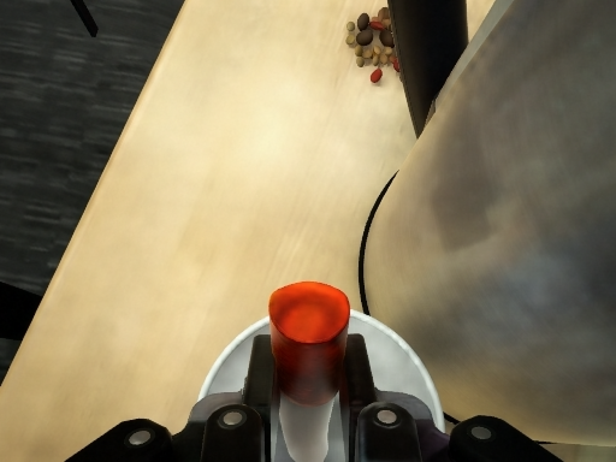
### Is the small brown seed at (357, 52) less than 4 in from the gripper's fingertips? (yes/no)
No

